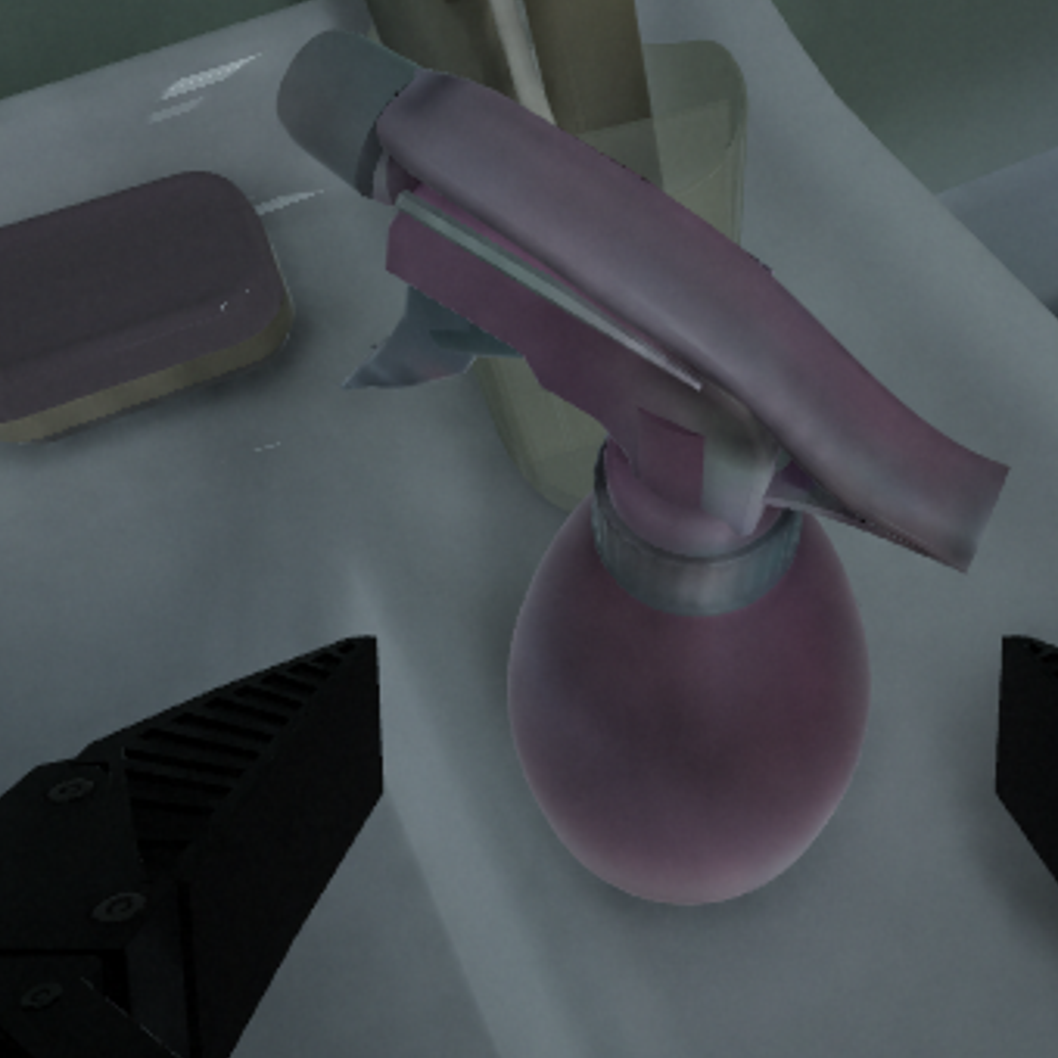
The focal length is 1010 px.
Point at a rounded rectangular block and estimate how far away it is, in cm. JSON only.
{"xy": [54, 418], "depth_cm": 30.5}
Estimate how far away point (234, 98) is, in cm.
35.1
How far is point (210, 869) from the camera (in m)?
0.10
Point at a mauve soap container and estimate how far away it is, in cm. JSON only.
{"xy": [38, 340], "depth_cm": 29.8}
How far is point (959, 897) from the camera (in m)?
0.25
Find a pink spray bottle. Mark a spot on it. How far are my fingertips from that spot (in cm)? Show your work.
Where the fingertips would meet: at (687, 662), depth ~ 18.8 cm
Pink spray bottle: at (698, 717), depth ~ 16.5 cm
Ahead = object depth - fingertip depth = 16.5 - 18.8 = -2.3 cm
Right of the fingertips ~ 0.1 cm
Down from the fingertips ~ 0.4 cm
Total distance = sqrt(ahead**2 + right**2 + down**2) = sqrt((-2.3)**2 + 0.1**2 + 0.4**2) = 2.3 cm
